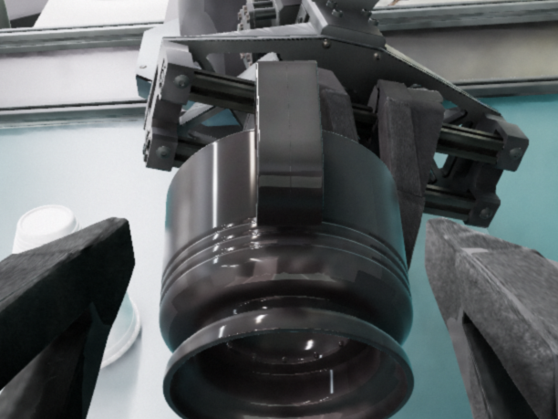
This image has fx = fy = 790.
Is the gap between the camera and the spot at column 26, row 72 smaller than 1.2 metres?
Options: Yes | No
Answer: Yes
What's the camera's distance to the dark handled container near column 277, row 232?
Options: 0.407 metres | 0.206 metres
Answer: 0.206 metres
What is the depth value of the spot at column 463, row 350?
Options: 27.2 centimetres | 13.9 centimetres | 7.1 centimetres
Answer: 13.9 centimetres
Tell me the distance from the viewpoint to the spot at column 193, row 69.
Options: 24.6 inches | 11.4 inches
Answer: 11.4 inches
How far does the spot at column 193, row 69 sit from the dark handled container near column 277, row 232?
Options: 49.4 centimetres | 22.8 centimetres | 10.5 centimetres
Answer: 10.5 centimetres
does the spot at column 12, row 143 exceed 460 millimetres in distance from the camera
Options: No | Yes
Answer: Yes
